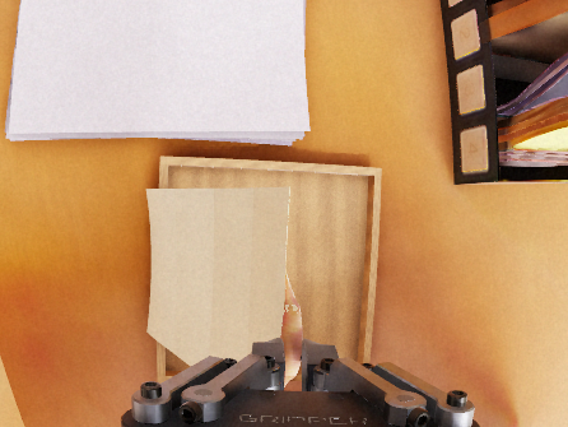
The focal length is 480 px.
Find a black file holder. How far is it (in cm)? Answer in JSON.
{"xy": [474, 64], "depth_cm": 47.9}
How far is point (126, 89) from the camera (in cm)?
44.9
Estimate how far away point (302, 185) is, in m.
0.499
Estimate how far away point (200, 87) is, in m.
0.465
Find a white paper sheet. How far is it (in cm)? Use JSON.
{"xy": [203, 43], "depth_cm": 46.7}
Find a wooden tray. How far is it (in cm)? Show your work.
Location: (215, 163)
Edge pixels: (160, 160), (377, 171)
Size in pixels = √((377 − 160)² + (171 − 160)²) = 217 px
Actual size ≈ 22.4 cm
Distance = focal length × actual size ÷ size in pixels = 480 × 22.4 ÷ 217 = 49.5 cm
